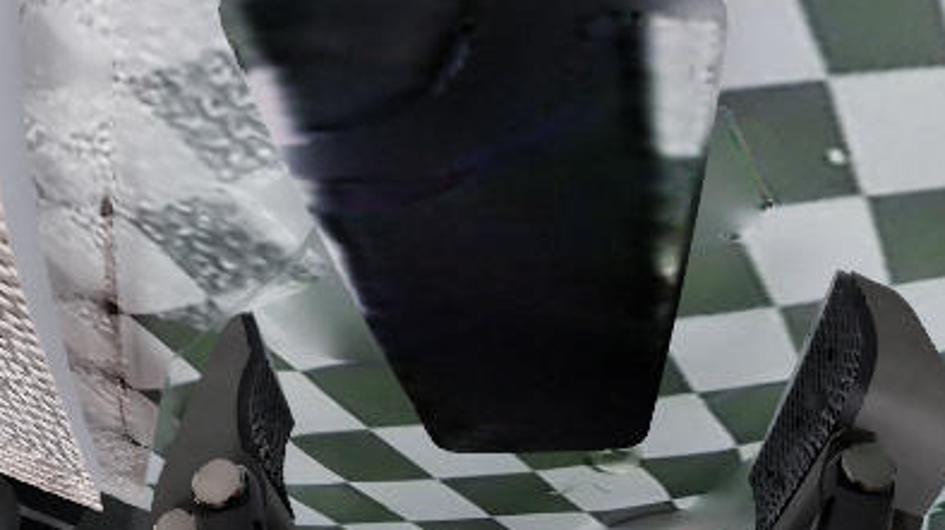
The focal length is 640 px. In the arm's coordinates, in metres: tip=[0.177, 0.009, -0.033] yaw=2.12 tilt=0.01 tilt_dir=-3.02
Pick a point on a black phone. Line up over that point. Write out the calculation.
Black phone: pixel (442, 101)
Going straight down, the gripper lands at: (535, 262)
Gap right in the picture ≈ -0.016 m
Gap up in the picture ≈ 0.038 m
Picture right, in the arm's axes = (cos(yaw), sin(yaw)) = (cos(2.12), sin(2.12)) = (-0.522, 0.853)
Picture up, in the arm's axes = (-sin(yaw), cos(yaw)) = (-0.853, -0.522)
Move = gap right · picture right + gap up · picture up = -0.016 · (-0.522, 0.853) + 0.038 · (-0.853, -0.522) = (-0.024, -0.033) m
Goal = tip + move = (0.177, 0.009) + (-0.024, -0.033) = (0.153, -0.024) m
Length of the move = √((-0.024)² + (-0.033)²) = 0.041 m
Already lined up (within 0.02 m)? 0.041 ≥ 0.02, so no
